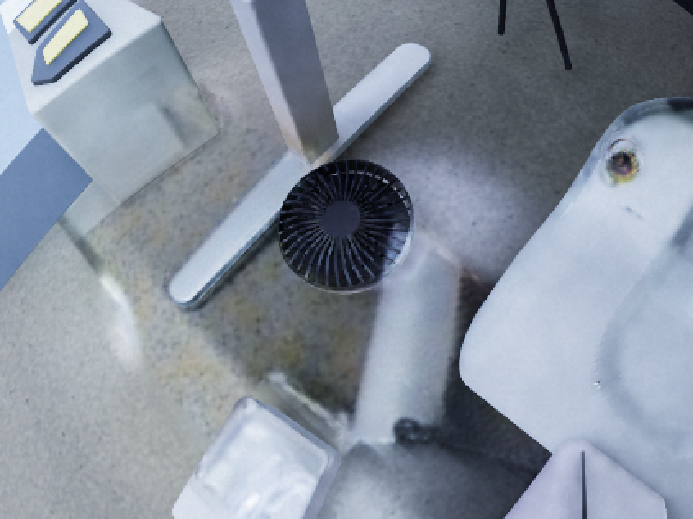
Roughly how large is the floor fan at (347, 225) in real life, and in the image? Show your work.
Actual span ≈ 20.5 cm
Edge pixels: (298, 275), (396, 176)
Span in pixels = √((396 − 298)² + (275 − 176)²) = 139 px
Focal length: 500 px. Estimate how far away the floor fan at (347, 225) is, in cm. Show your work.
Distance = focal length × actual span / span in pixels = 500 × 20.5 / 139 = 73.7 cm
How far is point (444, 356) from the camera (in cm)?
69.5
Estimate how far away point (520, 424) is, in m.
0.63
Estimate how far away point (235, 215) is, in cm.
81.6
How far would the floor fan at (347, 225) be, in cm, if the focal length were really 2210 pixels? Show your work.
Distance = focal length × actual span / span in pixels = 2210 × 20.5 / 139 = 325.9 cm
